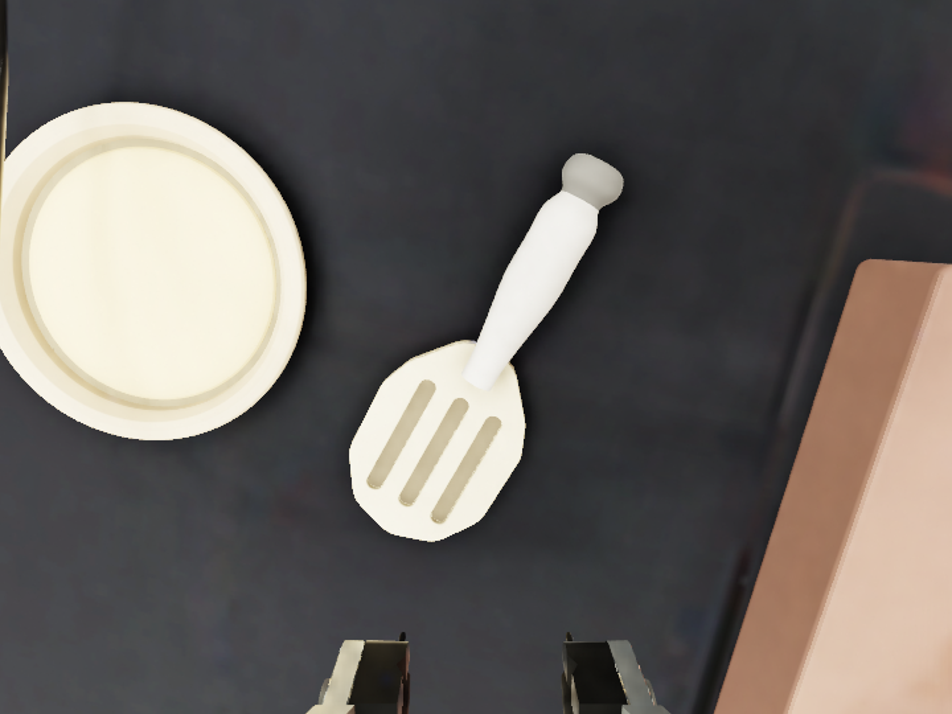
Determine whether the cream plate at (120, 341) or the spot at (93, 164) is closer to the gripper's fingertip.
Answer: The cream plate
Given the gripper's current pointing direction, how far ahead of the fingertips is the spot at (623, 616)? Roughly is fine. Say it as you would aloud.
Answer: Four inches
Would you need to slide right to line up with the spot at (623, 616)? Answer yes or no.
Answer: Yes
